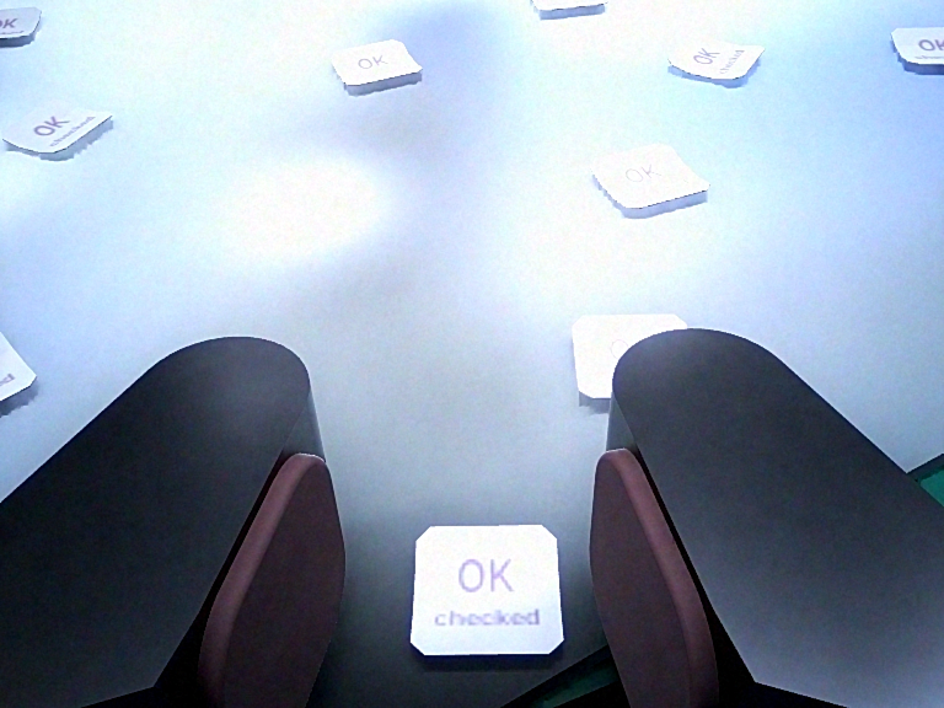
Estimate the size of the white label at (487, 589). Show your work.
Physical size: about 2.1 cm
Edge pixels: (414, 591), (559, 589)
Apparent size = sqrt((559 - 414)^2 + (591 - 589)^2) = 145 px
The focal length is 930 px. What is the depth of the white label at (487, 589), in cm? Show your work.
Distance = focal length * physical size / apparent size = 930 * 2.1 / 145 = 13.5 cm
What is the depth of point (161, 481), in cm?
9.6
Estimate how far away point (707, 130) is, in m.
0.22
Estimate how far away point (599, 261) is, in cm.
18.7
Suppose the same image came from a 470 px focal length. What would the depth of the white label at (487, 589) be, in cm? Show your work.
Distance = focal length * physical size / apparent size = 470 * 2.1 / 145 = 6.8 cm
